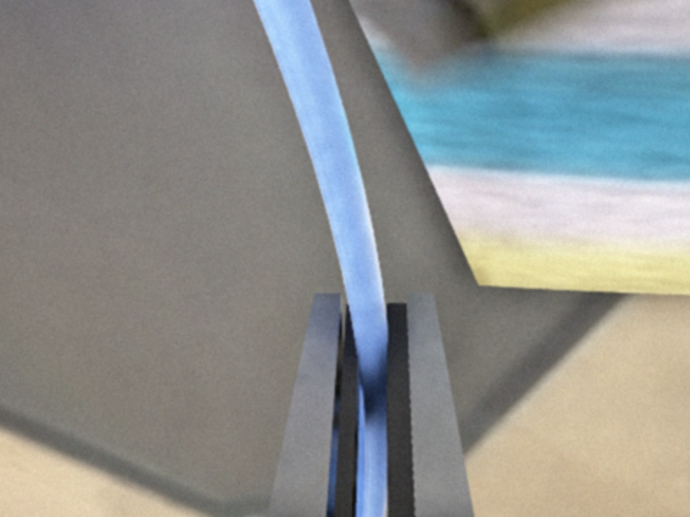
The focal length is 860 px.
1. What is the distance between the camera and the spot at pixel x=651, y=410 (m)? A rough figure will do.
0.19 m
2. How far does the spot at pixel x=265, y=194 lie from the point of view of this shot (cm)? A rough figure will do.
16 cm
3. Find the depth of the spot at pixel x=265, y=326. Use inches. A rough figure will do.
7 in
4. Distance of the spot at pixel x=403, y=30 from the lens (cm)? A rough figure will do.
14 cm
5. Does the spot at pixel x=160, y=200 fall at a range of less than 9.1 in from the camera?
Yep
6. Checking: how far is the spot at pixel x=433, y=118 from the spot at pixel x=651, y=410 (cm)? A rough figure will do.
9 cm
